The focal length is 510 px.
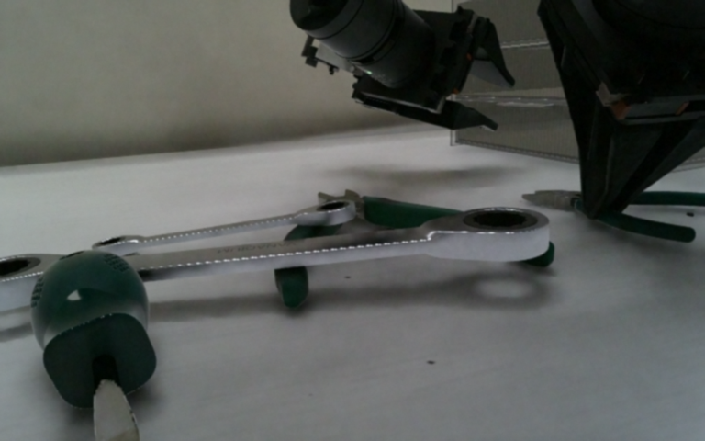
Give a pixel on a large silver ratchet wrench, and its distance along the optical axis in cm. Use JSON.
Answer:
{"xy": [474, 236], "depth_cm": 20.0}

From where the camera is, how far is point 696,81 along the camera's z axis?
8.61 inches

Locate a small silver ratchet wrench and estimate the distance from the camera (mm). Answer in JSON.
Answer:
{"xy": [331, 210], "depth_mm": 252}

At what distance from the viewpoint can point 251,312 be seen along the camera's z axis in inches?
8.00

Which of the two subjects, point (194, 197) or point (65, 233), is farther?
point (194, 197)

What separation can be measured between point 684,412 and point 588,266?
0.345ft

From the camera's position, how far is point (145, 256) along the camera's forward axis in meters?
0.210

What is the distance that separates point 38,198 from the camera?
0.431 meters

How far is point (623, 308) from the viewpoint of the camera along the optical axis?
0.633 ft

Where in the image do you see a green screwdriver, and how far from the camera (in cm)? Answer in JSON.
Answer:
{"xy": [84, 327], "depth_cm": 13.7}

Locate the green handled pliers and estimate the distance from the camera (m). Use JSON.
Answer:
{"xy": [622, 219], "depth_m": 0.268}

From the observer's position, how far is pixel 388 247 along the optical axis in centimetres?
20.4

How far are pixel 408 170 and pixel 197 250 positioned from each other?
0.298 metres

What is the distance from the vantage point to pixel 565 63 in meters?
0.272

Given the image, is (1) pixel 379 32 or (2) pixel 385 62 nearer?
(1) pixel 379 32

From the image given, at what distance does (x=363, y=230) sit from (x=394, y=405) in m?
0.168

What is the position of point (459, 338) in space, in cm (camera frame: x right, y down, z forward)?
(3.7, 4.1, 17.7)

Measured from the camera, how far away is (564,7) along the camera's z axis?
24.5 cm

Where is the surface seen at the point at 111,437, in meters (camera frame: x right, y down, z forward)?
(-0.053, 0.048, 0.114)

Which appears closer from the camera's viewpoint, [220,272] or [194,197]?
[220,272]

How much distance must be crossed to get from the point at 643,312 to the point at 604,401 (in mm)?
64
